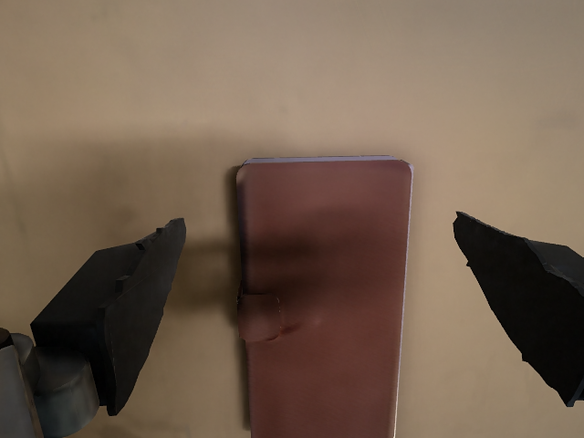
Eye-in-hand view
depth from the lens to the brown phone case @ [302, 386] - 22.1 cm
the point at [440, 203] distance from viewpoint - 21.4 cm
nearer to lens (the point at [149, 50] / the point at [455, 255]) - the point at [149, 50]
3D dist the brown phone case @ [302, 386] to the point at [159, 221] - 11.8 cm
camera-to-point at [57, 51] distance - 18.7 cm
